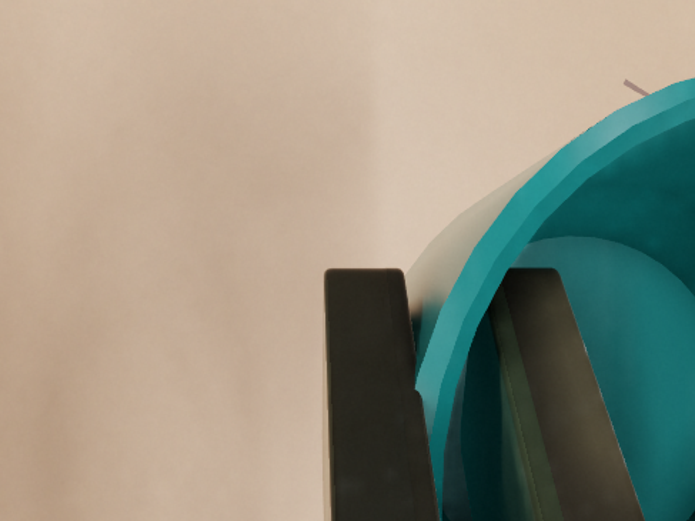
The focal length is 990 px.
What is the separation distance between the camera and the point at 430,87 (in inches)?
9.67

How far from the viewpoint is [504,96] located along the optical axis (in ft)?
0.82

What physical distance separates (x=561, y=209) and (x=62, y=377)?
147 mm

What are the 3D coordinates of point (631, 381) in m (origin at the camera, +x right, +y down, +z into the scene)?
(0.034, 0.014, 0.119)

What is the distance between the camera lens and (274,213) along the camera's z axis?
0.24 meters

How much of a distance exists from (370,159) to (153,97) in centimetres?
5.4

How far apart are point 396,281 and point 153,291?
0.16 metres

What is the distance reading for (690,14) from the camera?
26.3 centimetres

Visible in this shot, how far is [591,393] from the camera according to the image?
0.233 ft

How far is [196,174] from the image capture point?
23.2 centimetres

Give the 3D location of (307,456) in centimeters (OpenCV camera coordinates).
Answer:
(-0.9, 4.6, 23.4)

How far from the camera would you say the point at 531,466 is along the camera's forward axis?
0.214ft

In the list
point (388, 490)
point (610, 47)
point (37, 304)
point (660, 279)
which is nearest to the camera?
point (388, 490)

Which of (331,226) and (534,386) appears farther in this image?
(331,226)

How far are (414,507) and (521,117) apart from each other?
199 mm

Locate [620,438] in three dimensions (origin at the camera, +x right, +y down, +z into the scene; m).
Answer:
(0.032, 0.021, 0.119)

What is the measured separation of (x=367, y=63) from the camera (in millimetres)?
243

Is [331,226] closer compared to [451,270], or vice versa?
[451,270]

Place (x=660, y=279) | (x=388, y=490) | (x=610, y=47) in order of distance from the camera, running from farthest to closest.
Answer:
(x=610, y=47) > (x=660, y=279) > (x=388, y=490)

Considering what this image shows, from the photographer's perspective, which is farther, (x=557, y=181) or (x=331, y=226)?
(x=331, y=226)

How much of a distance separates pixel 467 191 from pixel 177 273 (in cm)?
7.4

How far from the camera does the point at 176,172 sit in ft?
0.76

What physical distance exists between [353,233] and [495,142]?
0.142 feet
